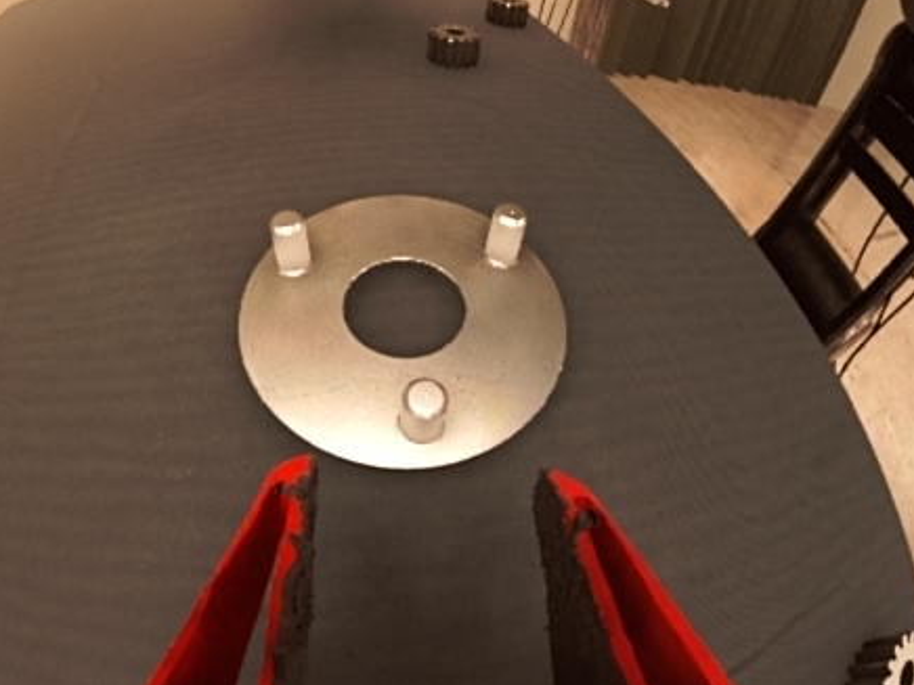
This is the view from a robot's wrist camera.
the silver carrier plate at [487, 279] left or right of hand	right
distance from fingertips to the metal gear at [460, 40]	33.1 centimeters
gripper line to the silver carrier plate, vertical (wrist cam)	up by 1.0 centimeters
